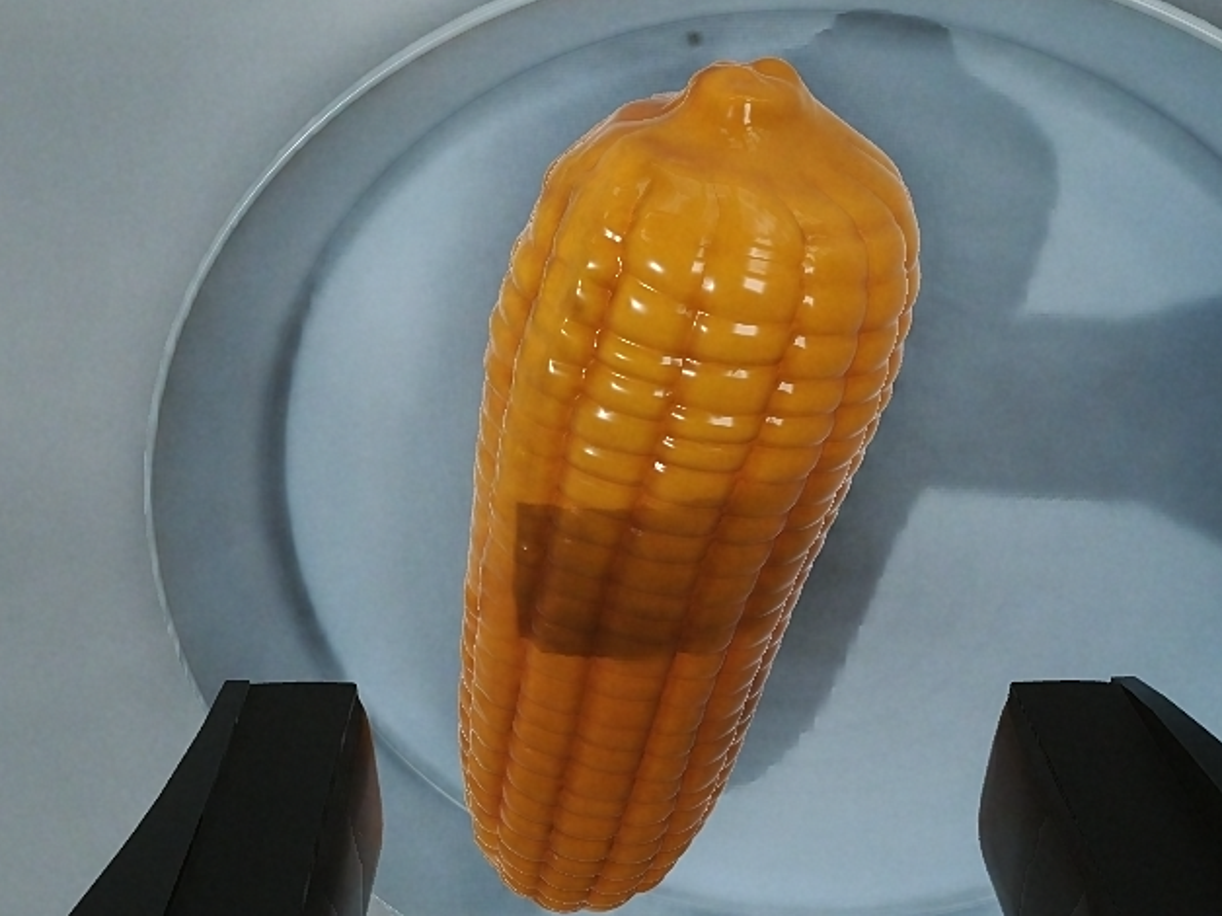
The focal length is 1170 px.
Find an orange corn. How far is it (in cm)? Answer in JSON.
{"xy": [616, 661], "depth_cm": 13.9}
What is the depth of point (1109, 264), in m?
0.15
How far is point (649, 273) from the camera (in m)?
0.11
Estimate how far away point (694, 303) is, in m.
0.11
